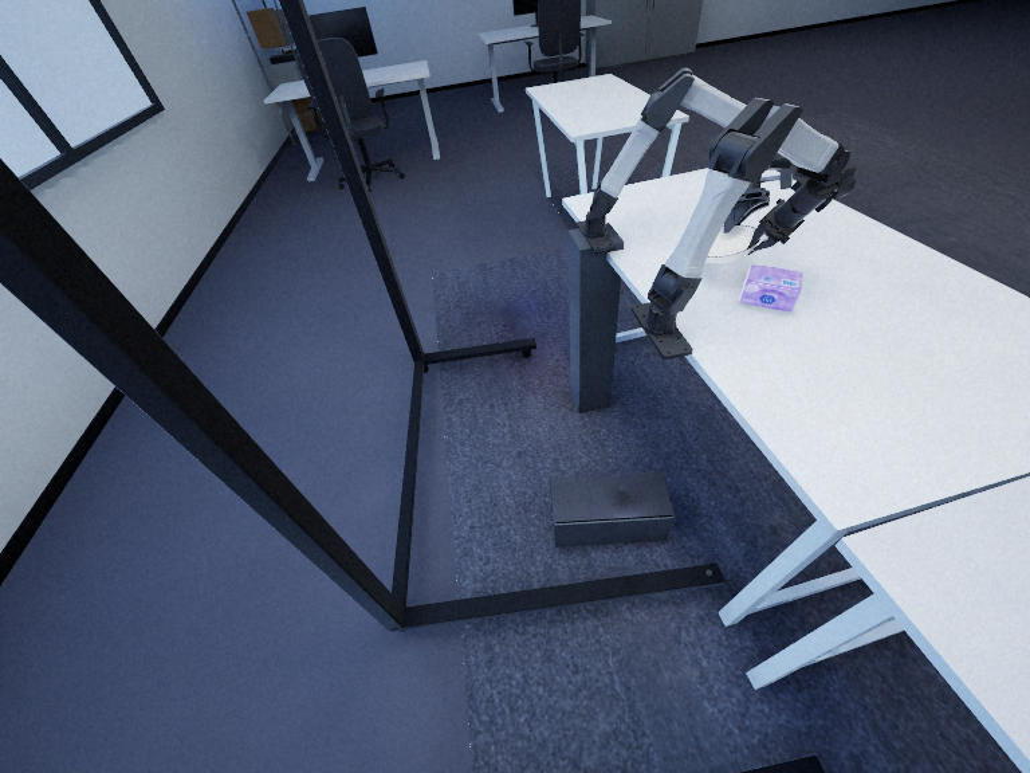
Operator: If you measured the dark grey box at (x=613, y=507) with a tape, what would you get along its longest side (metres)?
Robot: 0.38 m
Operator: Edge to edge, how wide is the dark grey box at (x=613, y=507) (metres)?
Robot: 0.23 m
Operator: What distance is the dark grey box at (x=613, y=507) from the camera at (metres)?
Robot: 1.36 m
